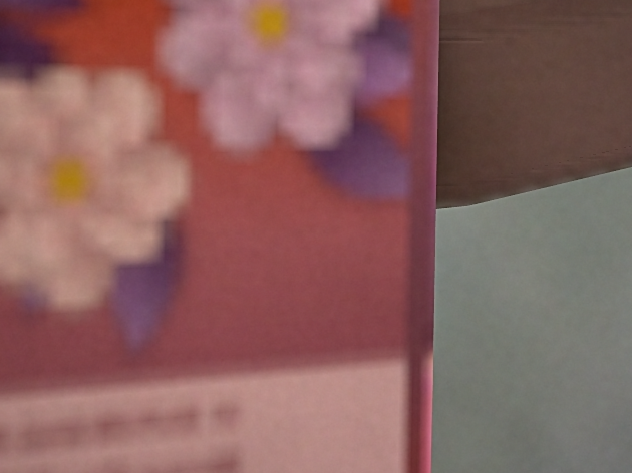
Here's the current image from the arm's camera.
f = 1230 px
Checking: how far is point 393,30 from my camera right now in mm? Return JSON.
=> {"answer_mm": 128}
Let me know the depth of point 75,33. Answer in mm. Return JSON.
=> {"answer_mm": 111}
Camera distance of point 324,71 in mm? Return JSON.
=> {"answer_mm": 124}
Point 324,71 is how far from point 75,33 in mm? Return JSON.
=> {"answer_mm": 26}
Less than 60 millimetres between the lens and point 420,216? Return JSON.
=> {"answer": false}
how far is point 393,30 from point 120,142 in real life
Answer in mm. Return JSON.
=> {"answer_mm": 32}
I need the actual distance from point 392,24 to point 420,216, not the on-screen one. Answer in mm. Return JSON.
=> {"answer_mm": 21}
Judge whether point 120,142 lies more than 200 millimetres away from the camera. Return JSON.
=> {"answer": false}
